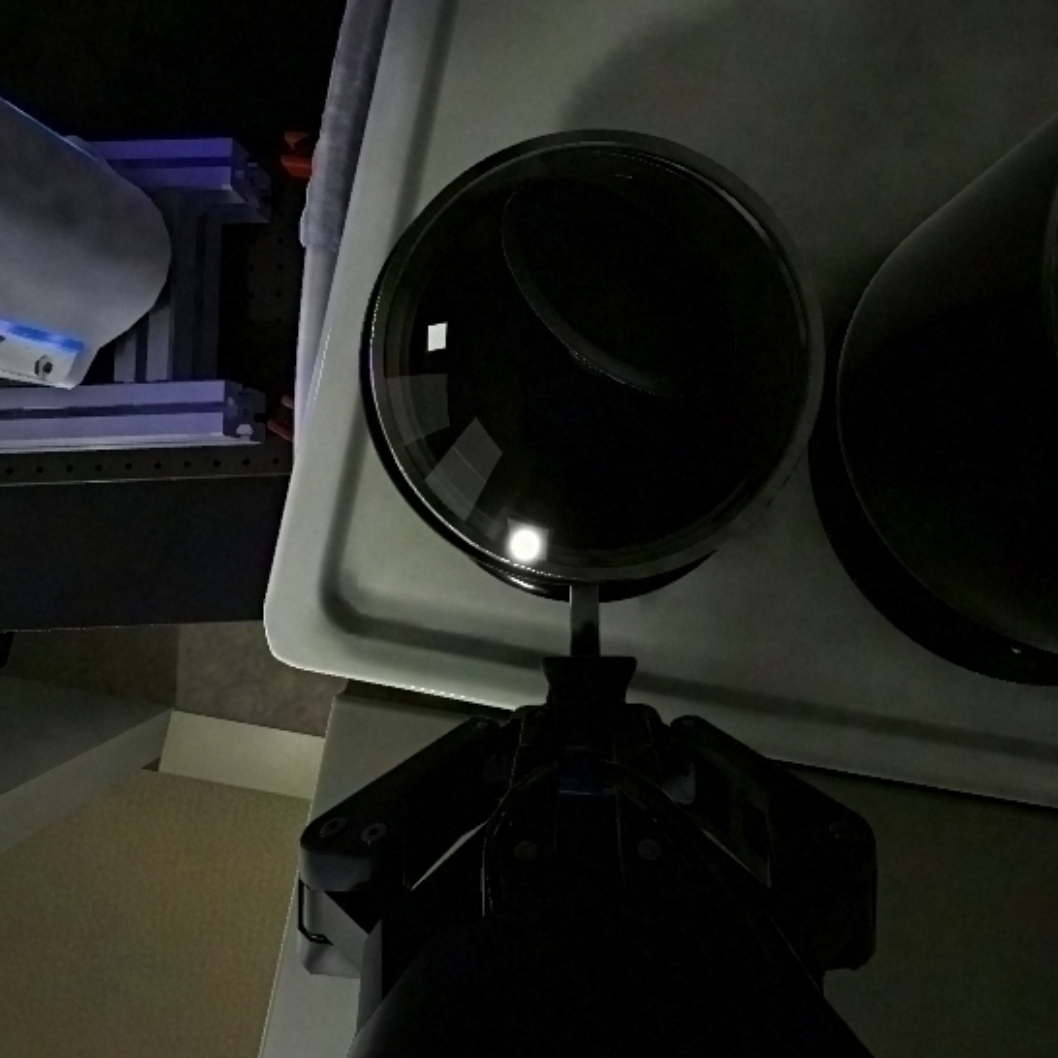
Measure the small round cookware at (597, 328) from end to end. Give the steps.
Real size ≈ 15.0 cm
Edge pixels: (597, 127), (597, 583)
Size in pixels = 583 − 127 = 456 px
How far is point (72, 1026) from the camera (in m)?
1.039
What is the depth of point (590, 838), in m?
0.097
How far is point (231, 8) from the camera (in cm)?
42.1
